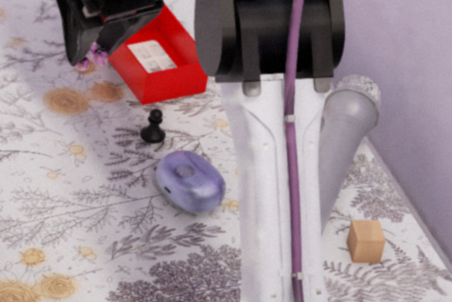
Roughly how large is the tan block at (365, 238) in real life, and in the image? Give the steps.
True span ≈ 3.5 cm
Endpoints: (365, 220), (365, 262)
Apparent span = 262 − 220 = 42 px
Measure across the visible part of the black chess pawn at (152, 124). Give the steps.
True span ≈ 3.1 cm
Endpoints: (152, 108), (152, 143)
Apparent span = 143 − 108 = 35 px
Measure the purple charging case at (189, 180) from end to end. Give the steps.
True span ≈ 6.3 cm
Endpoints: (162, 157), (218, 205)
Apparent span = √((218 − 162)² + (205 − 157)²) = 74 px
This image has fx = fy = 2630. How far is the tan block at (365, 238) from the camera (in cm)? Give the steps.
Distance from the camera = focal length × true span ÷ apparent span = 2630 × 3.5 ÷ 42 = 219.2 cm
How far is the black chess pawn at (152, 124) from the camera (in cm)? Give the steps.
Distance from the camera = focal length × true span ÷ apparent span = 2630 × 3.1 ÷ 35 = 232.9 cm
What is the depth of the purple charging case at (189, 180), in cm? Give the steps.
Distance from the camera = focal length × true span ÷ apparent span = 2630 × 6.3 ÷ 74 = 223.9 cm
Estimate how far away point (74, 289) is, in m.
2.110
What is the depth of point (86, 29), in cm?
216.1
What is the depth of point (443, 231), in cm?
228.7
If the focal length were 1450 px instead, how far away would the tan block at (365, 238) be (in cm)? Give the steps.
Distance from the camera = focal length × true span ÷ apparent span = 1450 × 3.5 ÷ 42 = 120.8 cm
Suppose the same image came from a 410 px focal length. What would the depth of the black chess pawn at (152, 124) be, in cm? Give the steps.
Distance from the camera = focal length × true span ÷ apparent span = 410 × 3.1 ÷ 35 = 36.3 cm
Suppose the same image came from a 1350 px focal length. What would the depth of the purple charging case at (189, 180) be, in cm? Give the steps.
Distance from the camera = focal length × true span ÷ apparent span = 1350 × 6.3 ÷ 74 = 114.9 cm
